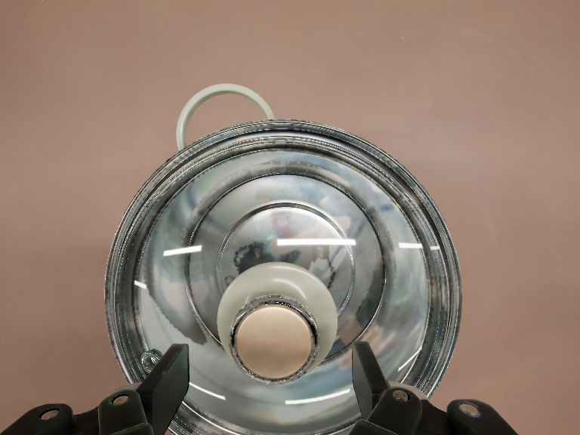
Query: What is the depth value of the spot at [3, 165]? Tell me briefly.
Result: Maybe 35 centimetres.
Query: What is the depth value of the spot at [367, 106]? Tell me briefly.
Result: Maybe 34 centimetres.
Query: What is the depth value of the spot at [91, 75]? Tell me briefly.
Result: Maybe 34 centimetres.
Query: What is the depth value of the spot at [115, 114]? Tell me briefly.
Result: Maybe 35 centimetres.
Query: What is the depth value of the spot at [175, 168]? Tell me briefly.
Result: Maybe 21 centimetres.
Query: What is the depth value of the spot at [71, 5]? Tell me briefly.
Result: Maybe 34 centimetres.
